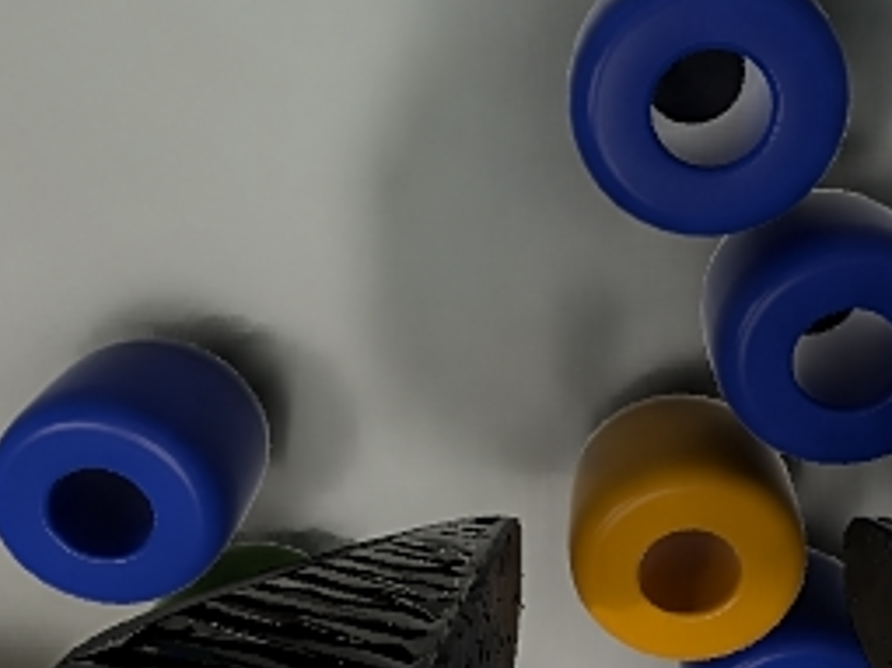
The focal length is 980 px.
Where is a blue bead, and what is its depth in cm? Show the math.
Location: (173, 417)
Edge pixels: (45, 385), (220, 559)
Apparent size = sqrt((220 - 45)**2 + (559 - 385)**2) = 247 px
True size ~ 2.8 cm
Depth = focal length * true size / apparent size = 980 * 2.8 / 247 = 11.1 cm
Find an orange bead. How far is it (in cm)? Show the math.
Location: (652, 557)
Edge pixels: (687, 396), (687, 661)
Apparent size = 661 - 396 = 265 px
True size ~ 3.1 cm
Depth = focal length * true size / apparent size = 980 * 3.1 / 265 = 11.5 cm
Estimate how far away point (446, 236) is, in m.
0.119
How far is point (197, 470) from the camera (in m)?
0.108
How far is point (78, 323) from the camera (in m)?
0.123
